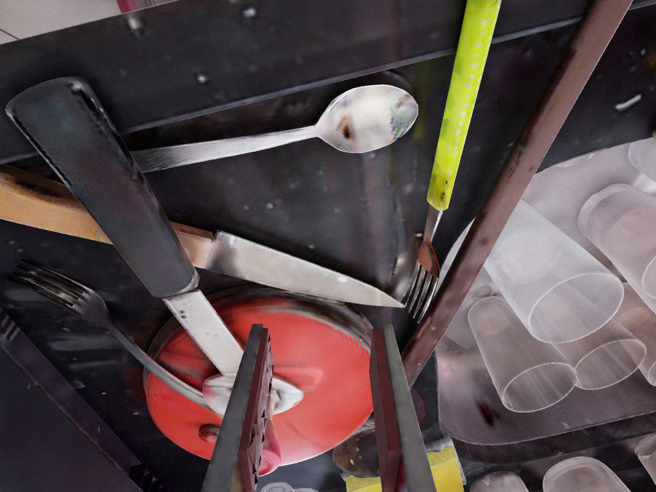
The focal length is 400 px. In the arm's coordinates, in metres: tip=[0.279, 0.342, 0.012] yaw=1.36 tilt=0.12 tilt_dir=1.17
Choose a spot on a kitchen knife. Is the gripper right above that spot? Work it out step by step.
Kitchen knife: pixel (338, 286)
Going straight down, the gripper lands at: (302, 207)
Error right in the image ≈ 0.020 m
Error up in the image ≈ -0.051 m
Image right, in the arm's axes = (cos(yaw), sin(yaw)) = (cos(1.36), sin(1.36)) = (0.209, 0.978)
Image up, in the arm's axes = (-sin(yaw), cos(yaw)) = (-0.978, 0.209)
Move = error right × image right + error up × image up = 0.020 × (0.209, 0.978) + (-0.051) × (-0.978, 0.209) = (0.054, 0.009) m
Goal = tip + move = (0.279, 0.342) + (0.054, 0.009) = (0.333, 0.351) m
Distance to move = √(0.054² + 0.009²) = 0.055 m
Lined up (within 0.02 m)? 0.055 ≥ 0.02, so no
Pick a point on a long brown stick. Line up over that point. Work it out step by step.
Long brown stick: pixel (477, 248)
Going straight down, the gripper lands at: (302, 207)
Error right in the image ≈ 0.096 m
Error up in the image ≈ -0.019 m
Image right, in the arm's axes = (cos(yaw), sin(yaw)) = (cos(1.36), sin(1.36)) = (0.209, 0.978)
Image up, in the arm's axes = (-sin(yaw), cos(yaw)) = (-0.978, 0.209)
Move = error right × image right + error up × image up = 0.096 × (0.209, 0.978) + (-0.019) × (-0.978, 0.209) = (0.039, 0.090) m
Goal = tip + move = (0.279, 0.342) + (0.039, 0.090) = (0.318, 0.432) m
Distance to move = √(0.039² + 0.090²) = 0.098 m
Lined up already (within 0.02 m)? 0.098 ≥ 0.02, so no
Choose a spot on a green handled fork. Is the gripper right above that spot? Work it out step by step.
Green handled fork: pixel (441, 177)
Going straight down, the gripper lands at: (302, 207)
Error right in the image ≈ 0.067 m
Error up in the image ≈ 0.026 m
Image right, in the arm's axes = (cos(yaw), sin(yaw)) = (cos(1.36), sin(1.36)) = (0.209, 0.978)
Image up, in the arm's axes = (-sin(yaw), cos(yaw)) = (-0.978, 0.209)
Move = error right × image right + error up × image up = 0.067 × (0.209, 0.978) + 0.026 × (-0.978, 0.209) = (-0.011, 0.071) m
Goal = tip + move = (0.279, 0.342) + (-0.011, 0.071) = (0.268, 0.413) m
Distance to move = √((-0.011)² + 0.071²) = 0.072 m
Lined up (within 0.02 m)? 0.072 ≥ 0.02, so no
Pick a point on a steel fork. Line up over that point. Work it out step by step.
Steel fork: pixel (90, 309)
Going straight down, the gripper lands at: (302, 207)
Error right in the image ≈ -0.128 m
Error up in the image ≈ -0.059 m
Image right, in the arm's axes = (cos(yaw), sin(yaw)) = (cos(1.36), sin(1.36)) = (0.209, 0.978)
Image up, in the arm's axes = (-sin(yaw), cos(yaw)) = (-0.978, 0.209)
Move = error right × image right + error up × image up = -0.128 × (0.209, 0.978) + (-0.059) × (-0.978, 0.209) = (0.031, -0.138) m
Goal = tip + move = (0.279, 0.342) + (0.031, -0.138) = (0.310, 0.204) m
Distance to move = √(0.031² + (-0.138)²) = 0.141 m
Lined up already (within 0.02 m)? 0.141 ≥ 0.02, so no
